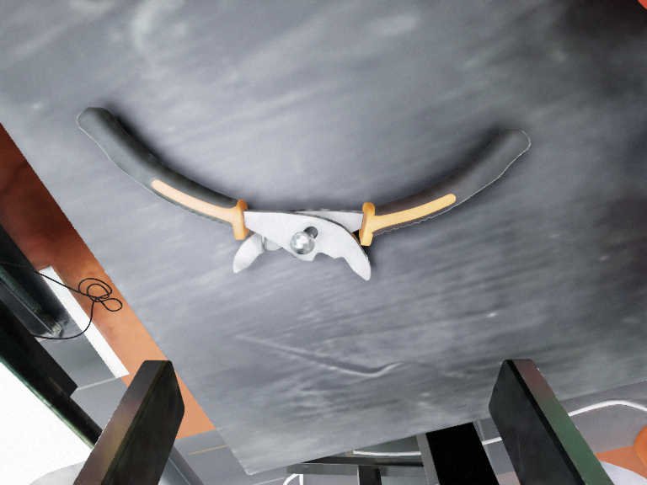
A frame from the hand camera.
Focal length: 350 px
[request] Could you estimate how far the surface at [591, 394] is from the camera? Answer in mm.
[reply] 1196
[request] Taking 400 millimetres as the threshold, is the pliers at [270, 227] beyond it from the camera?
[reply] No
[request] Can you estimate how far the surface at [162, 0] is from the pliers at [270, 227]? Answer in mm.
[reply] 108
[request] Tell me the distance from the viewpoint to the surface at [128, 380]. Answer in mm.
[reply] 1192
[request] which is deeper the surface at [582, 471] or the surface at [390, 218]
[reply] surface at [390, 218]
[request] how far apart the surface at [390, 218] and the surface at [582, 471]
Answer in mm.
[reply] 118
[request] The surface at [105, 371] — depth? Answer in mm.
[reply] 1178
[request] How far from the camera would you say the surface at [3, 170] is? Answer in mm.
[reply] 911
